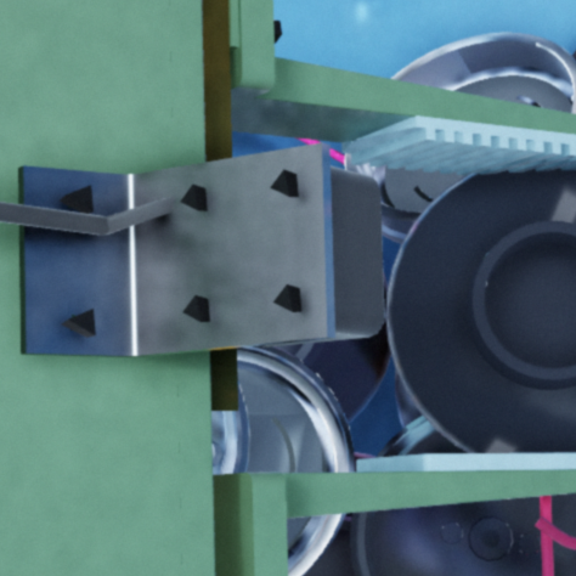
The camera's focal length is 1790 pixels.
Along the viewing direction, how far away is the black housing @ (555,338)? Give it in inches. 13.2 inches
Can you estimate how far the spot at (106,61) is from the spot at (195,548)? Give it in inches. 2.9 inches
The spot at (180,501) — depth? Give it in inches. 10.5 inches
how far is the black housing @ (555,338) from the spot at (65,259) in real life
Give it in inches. 4.4 inches
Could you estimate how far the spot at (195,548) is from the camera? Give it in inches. 10.5 inches
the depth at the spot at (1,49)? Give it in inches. 10.3 inches
